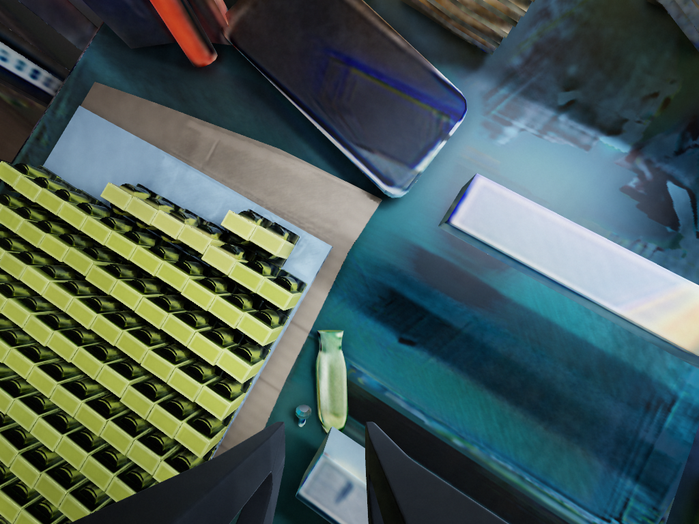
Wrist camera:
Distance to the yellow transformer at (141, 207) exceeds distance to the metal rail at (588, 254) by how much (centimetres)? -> Roughly 7.1 centimeters farther from the camera.
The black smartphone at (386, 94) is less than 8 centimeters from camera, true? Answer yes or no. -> no
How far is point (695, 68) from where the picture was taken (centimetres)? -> That's 16.6 centimeters.
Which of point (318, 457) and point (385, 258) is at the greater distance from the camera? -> It's point (385, 258).
